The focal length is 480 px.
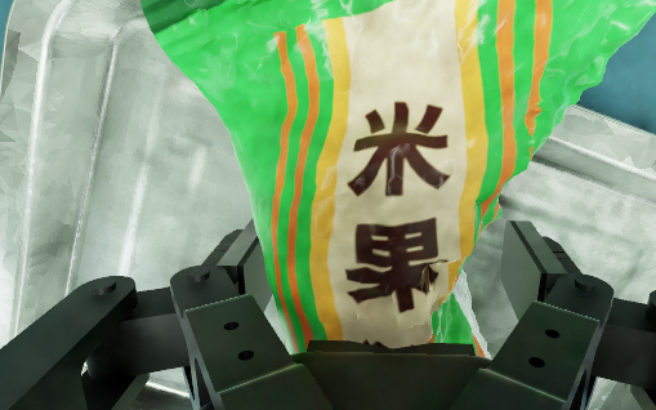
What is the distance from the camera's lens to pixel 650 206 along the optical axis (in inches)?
6.10

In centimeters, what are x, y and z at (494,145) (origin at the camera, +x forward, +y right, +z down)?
(8.4, 3.1, -1.1)

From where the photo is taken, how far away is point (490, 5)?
8.7 centimetres

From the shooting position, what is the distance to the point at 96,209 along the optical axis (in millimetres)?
184

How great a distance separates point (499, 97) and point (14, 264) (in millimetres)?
168

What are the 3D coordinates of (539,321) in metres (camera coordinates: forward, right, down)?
(0.082, 0.038, 0.021)

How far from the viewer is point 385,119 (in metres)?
0.092

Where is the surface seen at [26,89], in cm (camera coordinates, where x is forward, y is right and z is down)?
(15.3, -8.7, -3.4)

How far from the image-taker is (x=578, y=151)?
13.6 cm

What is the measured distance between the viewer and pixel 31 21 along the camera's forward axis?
0.145 metres

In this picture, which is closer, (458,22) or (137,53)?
(458,22)

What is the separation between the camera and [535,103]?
84 millimetres

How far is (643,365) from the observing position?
0.096 m

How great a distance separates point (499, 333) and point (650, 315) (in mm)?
90

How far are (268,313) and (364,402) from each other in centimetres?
12.0

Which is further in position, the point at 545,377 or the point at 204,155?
the point at 204,155

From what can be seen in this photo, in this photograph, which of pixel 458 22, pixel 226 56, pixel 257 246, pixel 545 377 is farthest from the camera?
pixel 257 246

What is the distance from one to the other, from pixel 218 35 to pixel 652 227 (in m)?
0.155

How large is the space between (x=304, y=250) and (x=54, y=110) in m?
0.109

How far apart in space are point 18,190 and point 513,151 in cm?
15.4

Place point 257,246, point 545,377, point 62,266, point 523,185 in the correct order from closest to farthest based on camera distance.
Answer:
point 545,377 < point 257,246 < point 523,185 < point 62,266

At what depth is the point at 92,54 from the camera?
159mm

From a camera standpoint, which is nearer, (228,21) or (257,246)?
(228,21)
